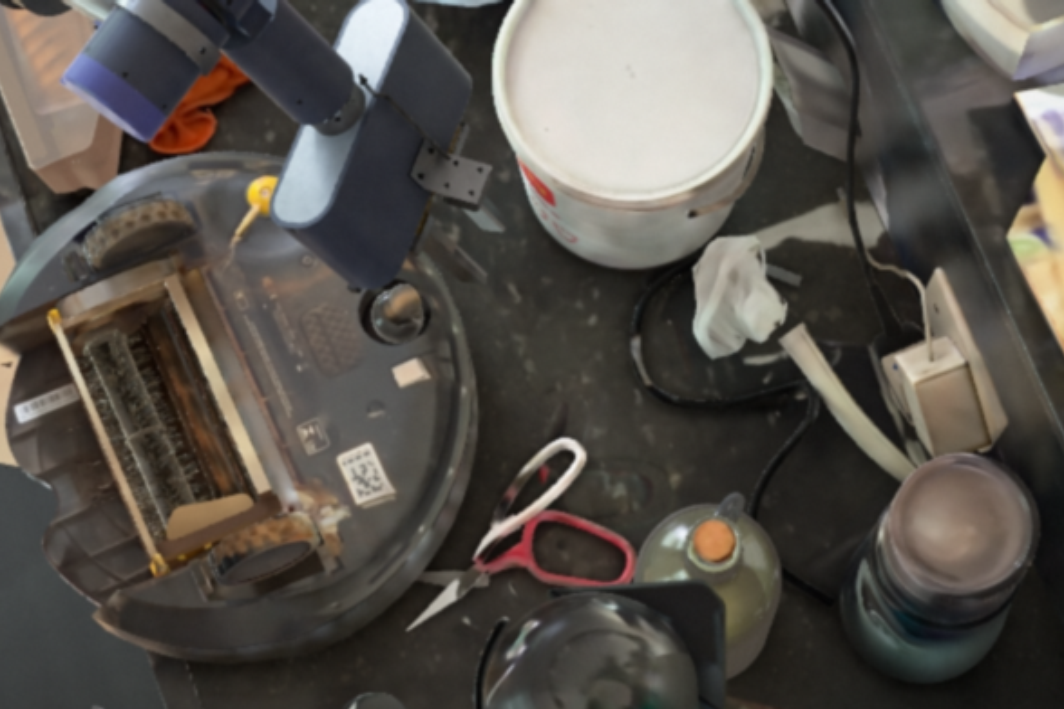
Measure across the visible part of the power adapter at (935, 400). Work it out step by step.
Real size ≈ 4.8 cm
Edges: (910, 409), (977, 388)
Apparent size = √((977 − 910)² + (409 − 388)²) = 70 px
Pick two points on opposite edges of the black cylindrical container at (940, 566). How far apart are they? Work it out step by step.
Real size ≈ 10.0 cm
Edges: (869, 531), (1011, 602)
Apparent size = √((1011 − 869)² + (602 − 531)²) = 159 px
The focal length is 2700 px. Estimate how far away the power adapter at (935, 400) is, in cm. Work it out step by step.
Distance = focal length × real size ÷ apparent size = 2700 × 4.8 ÷ 70 = 185.1 cm
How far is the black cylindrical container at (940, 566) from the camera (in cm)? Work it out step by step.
Distance = focal length × real size ÷ apparent size = 2700 × 10.0 ÷ 159 = 169.8 cm
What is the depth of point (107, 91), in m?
1.466
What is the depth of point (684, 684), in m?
1.534
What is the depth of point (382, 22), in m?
1.629
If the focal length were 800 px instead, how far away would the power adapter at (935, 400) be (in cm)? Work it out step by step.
Distance = focal length × real size ÷ apparent size = 800 × 4.8 ÷ 70 = 54.9 cm
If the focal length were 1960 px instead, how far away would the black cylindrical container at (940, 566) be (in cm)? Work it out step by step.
Distance = focal length × real size ÷ apparent size = 1960 × 10.0 ÷ 159 = 123.3 cm
